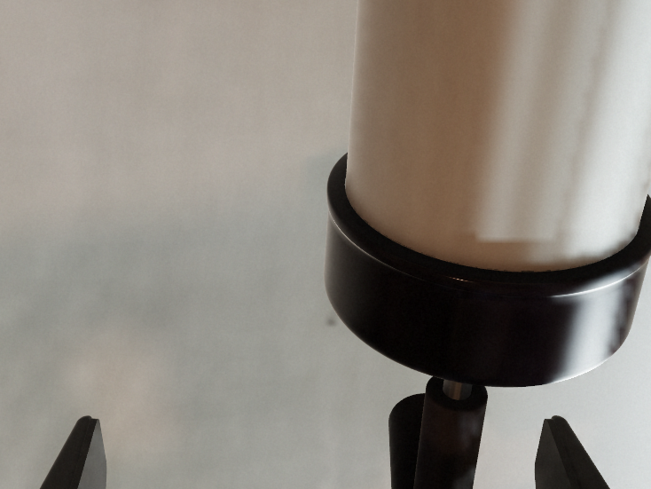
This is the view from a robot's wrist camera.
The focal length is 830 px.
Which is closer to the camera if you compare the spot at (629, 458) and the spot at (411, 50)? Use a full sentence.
Between the spot at (629, 458) and the spot at (411, 50), the one more in the foreground is the spot at (411, 50).
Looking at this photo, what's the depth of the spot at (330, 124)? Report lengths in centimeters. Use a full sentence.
The spot at (330, 124) lies at roughly 19.5 centimetres from the camera.
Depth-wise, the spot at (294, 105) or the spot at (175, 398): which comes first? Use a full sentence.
Looking at the spot at (294, 105) and the spot at (175, 398), the camera sits closer to the spot at (294, 105).
